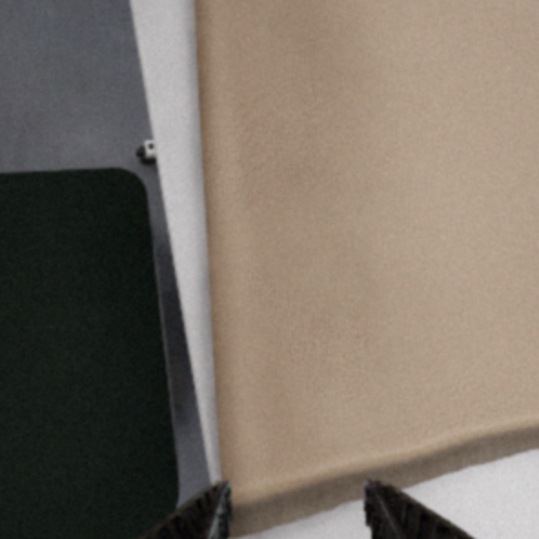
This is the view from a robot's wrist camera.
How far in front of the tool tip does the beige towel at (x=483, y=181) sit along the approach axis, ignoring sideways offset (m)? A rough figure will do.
Still 0.14m.

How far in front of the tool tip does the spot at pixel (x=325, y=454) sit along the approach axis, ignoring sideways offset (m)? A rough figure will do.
Still 0.04m.

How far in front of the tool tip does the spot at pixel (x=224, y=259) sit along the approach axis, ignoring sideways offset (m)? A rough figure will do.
Still 0.07m.

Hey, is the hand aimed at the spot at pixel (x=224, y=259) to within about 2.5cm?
no

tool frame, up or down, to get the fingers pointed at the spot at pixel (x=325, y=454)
Move down.

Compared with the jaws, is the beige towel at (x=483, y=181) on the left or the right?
Right!

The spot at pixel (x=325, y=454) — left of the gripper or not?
no

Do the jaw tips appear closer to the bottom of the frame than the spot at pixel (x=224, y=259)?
Yes.

